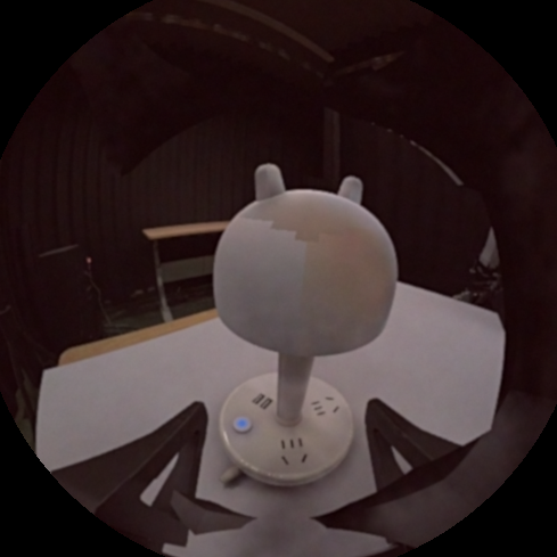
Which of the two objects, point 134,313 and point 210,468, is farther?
point 134,313

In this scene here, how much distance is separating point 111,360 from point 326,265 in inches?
12.42

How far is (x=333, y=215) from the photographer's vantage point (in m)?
0.066

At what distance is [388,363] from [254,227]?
0.266 meters

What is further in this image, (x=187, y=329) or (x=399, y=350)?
(x=187, y=329)

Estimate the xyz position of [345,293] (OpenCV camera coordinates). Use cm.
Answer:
(2.1, 0.5, 6.2)

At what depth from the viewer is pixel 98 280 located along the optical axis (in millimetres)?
1332

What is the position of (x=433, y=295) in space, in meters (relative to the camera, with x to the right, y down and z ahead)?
(0.418, 0.048, 0.457)

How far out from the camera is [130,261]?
59.97 inches

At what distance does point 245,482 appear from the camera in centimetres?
10.6

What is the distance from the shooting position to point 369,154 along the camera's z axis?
135.9 cm

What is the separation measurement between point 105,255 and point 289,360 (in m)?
1.921

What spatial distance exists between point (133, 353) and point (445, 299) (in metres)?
0.686

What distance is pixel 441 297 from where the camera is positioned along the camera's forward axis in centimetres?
44.2

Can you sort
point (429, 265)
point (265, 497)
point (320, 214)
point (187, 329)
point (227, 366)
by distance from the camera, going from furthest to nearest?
point (429, 265)
point (187, 329)
point (227, 366)
point (265, 497)
point (320, 214)

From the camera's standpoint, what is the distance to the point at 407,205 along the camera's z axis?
1.221 metres

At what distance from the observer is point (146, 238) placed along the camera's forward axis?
1576 mm

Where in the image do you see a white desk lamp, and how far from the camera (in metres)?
(281, 268), 0.063 metres
